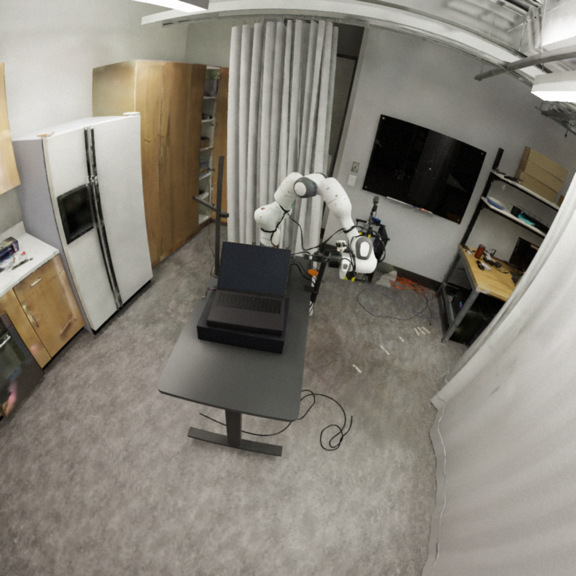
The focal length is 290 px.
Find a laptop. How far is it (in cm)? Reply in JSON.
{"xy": [242, 268], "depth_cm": 138.3}
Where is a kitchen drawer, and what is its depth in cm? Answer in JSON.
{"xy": [49, 271], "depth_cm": 156.3}
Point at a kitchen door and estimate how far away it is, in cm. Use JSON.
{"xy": [63, 316], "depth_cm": 179.8}
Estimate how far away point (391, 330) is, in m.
2.773
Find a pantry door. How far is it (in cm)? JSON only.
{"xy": [167, 172], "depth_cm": 254.0}
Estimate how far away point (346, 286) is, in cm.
321.9
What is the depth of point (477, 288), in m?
2.240
